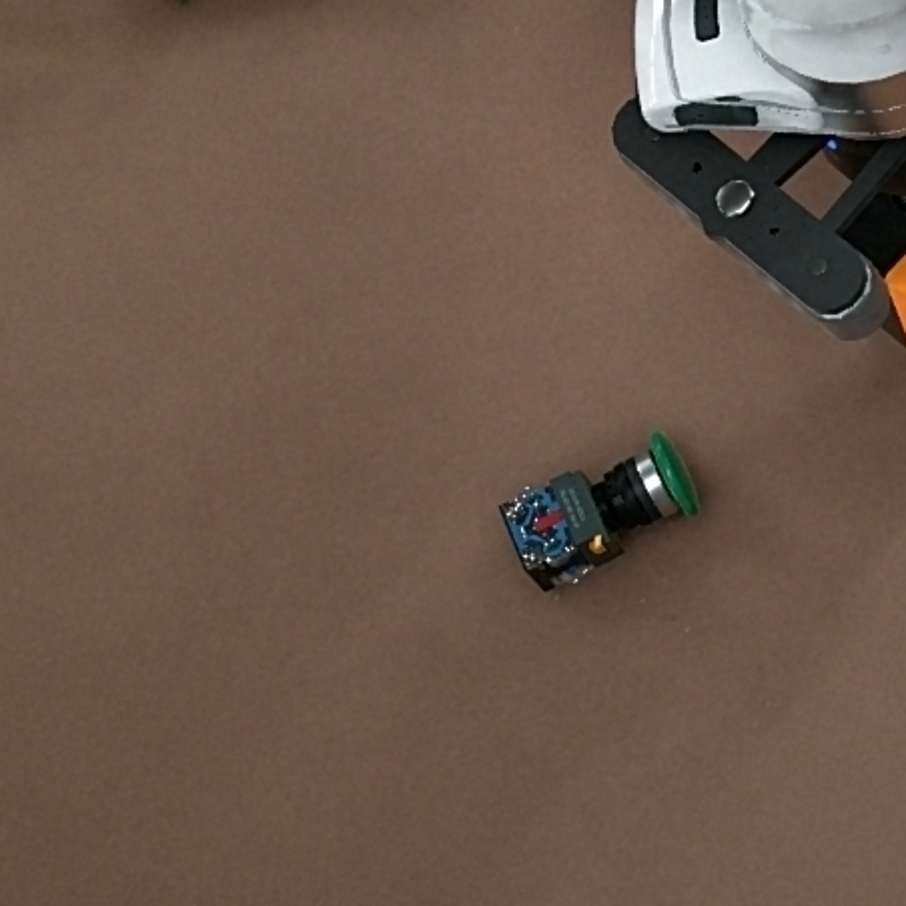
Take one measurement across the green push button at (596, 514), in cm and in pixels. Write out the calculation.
Actual size: about 8.0 cm
Opposite edges: (515, 550), (689, 474)
Size in pixels = sqrt((689 - 515)^2 + (550 - 474)^2) = 190 px
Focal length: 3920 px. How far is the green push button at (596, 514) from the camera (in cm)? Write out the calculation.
Distance = focal length * actual size / size in pixels = 3920 * 8.0 / 190 = 165.1 cm
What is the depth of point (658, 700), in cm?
163.8
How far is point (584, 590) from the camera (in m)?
1.67
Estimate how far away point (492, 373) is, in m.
1.72
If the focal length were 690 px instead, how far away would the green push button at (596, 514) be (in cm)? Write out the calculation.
Distance = focal length * actual size / size in pixels = 690 * 8.0 / 190 = 29.1 cm
